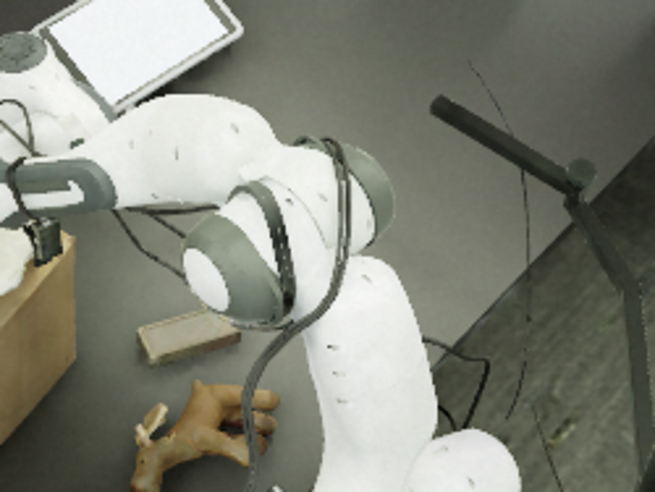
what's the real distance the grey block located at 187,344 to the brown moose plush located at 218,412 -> approximately 0.12 m
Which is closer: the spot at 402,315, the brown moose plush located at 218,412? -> the spot at 402,315
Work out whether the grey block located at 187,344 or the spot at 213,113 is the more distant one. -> the grey block located at 187,344
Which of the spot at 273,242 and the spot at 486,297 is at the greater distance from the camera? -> the spot at 486,297
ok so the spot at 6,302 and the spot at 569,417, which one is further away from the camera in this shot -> the spot at 569,417
